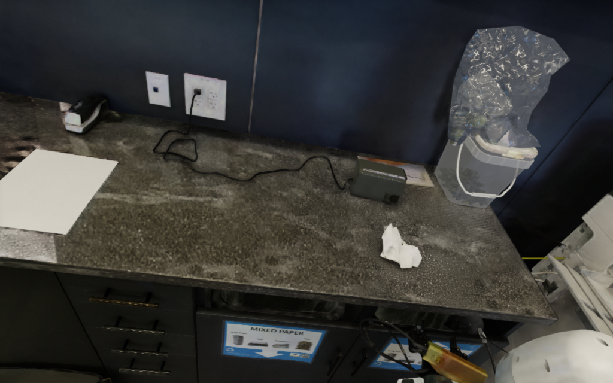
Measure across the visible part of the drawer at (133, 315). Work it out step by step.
True size ≈ 6.5 cm
Edges: (132, 332), (134, 307)
Size in the image = √((134 - 132)² + (332 - 307)²) = 25 px
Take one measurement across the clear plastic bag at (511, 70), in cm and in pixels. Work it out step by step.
True size ≈ 34.1 cm
Edges: (486, 142), (526, 28)
Size in the image = √((526 - 486)² + (142 - 28)²) = 121 px
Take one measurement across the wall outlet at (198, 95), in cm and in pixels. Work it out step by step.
True size ≈ 14.0 cm
Edges: (184, 93), (226, 100)
Size in the image = √((226 - 184)² + (100 - 93)²) = 43 px
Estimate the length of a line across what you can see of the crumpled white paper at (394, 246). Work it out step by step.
True size ≈ 12.5 cm
Edges: (382, 235), (414, 266)
Size in the image = √((414 - 382)² + (266 - 235)²) = 45 px
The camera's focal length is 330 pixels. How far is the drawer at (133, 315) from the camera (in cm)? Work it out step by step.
Distance = focal length × true size / size in the image = 330 × 6.5 / 25 = 85.8 cm
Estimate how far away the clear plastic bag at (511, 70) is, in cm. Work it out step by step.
Distance = focal length × true size / size in the image = 330 × 34.1 / 121 = 93.0 cm
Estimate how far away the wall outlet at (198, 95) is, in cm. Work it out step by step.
Distance = focal length × true size / size in the image = 330 × 14.0 / 43 = 107.4 cm
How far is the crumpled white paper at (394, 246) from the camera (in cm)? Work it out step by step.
Distance = focal length × true size / size in the image = 330 × 12.5 / 45 = 91.7 cm
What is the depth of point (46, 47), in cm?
101.6
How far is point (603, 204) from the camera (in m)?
1.11
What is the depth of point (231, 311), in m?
0.89
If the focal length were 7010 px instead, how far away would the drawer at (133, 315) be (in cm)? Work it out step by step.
Distance = focal length × true size / size in the image = 7010 × 6.5 / 25 = 1822.6 cm
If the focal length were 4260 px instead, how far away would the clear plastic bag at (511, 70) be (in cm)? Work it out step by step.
Distance = focal length × true size / size in the image = 4260 × 34.1 / 121 = 1200.5 cm
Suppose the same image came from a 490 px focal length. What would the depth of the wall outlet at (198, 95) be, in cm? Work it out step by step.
Distance = focal length × true size / size in the image = 490 × 14.0 / 43 = 159.5 cm
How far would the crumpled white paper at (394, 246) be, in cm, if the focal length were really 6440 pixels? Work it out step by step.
Distance = focal length × true size / size in the image = 6440 × 12.5 / 45 = 1788.9 cm
